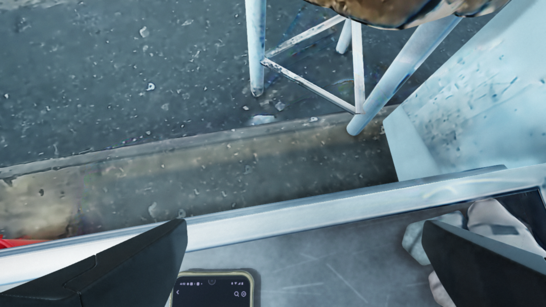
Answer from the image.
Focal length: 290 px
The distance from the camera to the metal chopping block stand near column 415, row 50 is 58.9 centimeters.
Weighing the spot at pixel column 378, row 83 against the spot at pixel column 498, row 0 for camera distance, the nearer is the spot at pixel column 498, row 0.
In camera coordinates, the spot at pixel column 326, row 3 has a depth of 39.5 centimeters.
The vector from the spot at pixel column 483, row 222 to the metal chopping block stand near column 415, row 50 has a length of 42.8 centimeters.
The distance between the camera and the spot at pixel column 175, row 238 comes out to 9.5 centimeters.
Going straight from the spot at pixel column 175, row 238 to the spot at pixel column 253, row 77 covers 98.9 centimeters.
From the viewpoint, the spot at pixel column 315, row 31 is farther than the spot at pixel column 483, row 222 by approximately 70.6 centimeters.
